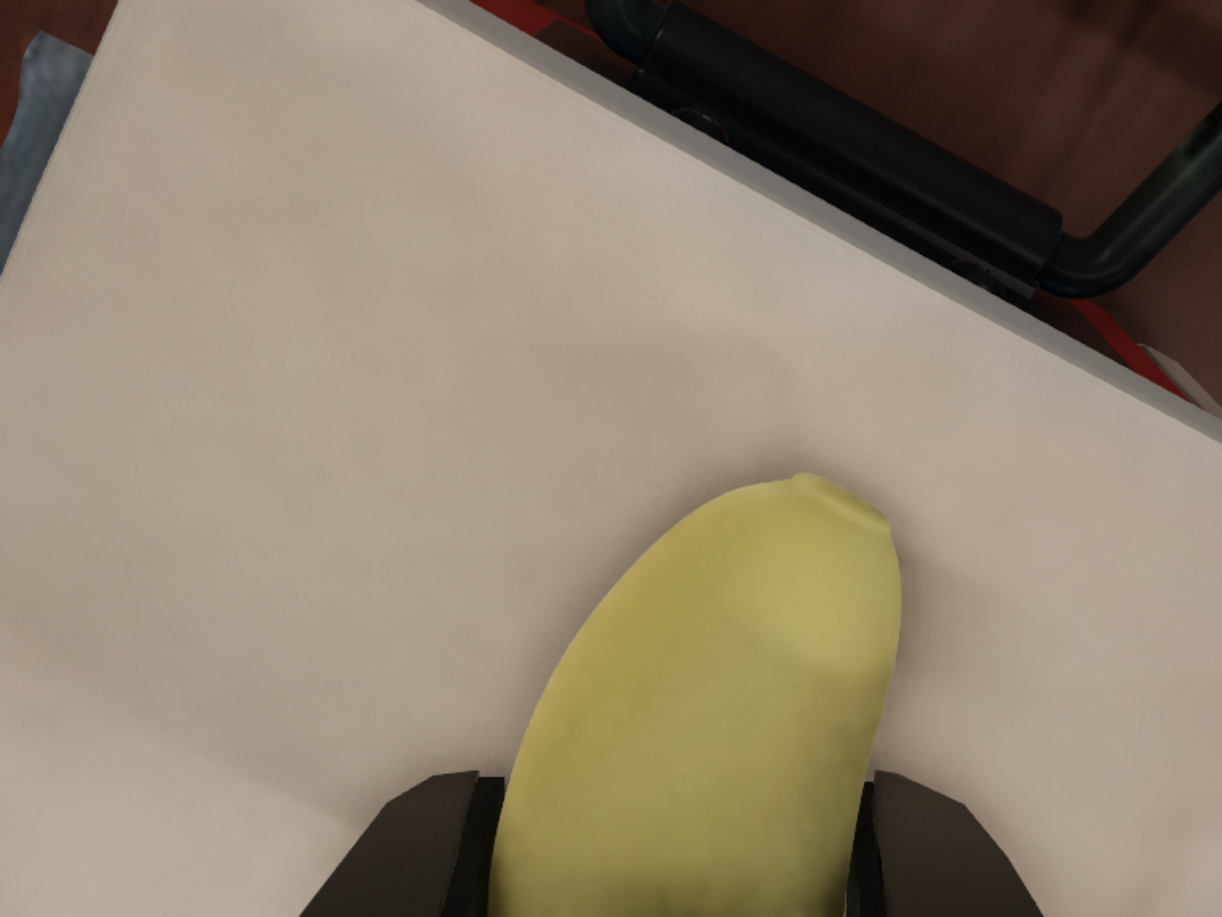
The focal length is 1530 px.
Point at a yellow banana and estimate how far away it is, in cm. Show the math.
Location: (688, 715)
Endpoints: (552, 675), (874, 740)
Apparent span = sqrt((874 - 552)^2 + (740 - 675)^2) = 328 px
Physical span ≈ 2.8 cm
Distance from the camera = focal length * physical span / apparent span = 1530 * 2.8 / 328 = 13.1 cm
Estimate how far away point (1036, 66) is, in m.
0.238
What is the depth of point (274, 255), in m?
0.146
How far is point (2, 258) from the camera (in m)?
0.252
